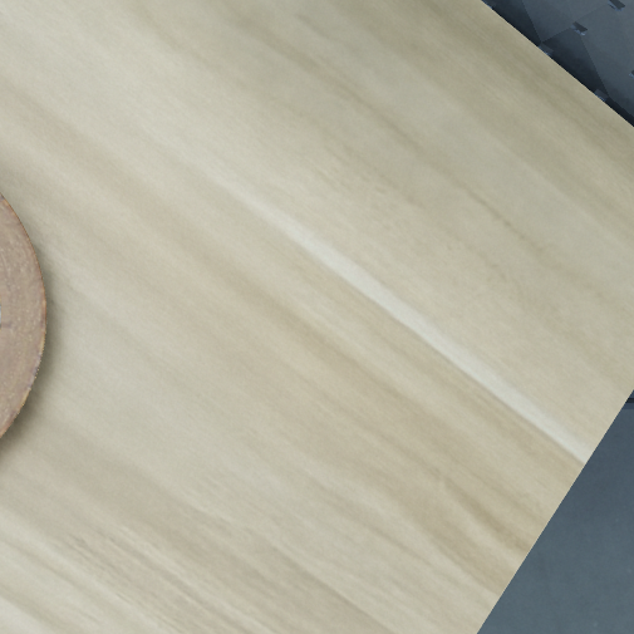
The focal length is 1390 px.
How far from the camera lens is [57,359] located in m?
0.411

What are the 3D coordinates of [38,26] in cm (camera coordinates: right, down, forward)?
(-8.3, -8.6, 41.9)

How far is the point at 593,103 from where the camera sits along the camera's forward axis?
1.533 feet

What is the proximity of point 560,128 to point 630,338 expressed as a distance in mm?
73

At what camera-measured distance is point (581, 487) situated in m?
1.136

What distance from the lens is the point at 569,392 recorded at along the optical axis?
45.6 centimetres

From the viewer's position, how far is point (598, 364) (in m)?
0.459

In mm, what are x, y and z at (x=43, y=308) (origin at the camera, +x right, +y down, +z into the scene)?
(-79, -2, 399)

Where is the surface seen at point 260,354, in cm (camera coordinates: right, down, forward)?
(-1.7, 1.2, 42.8)

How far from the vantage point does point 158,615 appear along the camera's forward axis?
1.352ft

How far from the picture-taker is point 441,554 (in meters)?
0.438

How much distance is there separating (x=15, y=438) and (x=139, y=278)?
0.061 metres

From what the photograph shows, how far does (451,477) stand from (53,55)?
7.03 inches

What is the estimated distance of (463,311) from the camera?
448 mm

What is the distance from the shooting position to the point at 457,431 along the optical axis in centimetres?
44.4

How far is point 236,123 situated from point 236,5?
1.45 inches
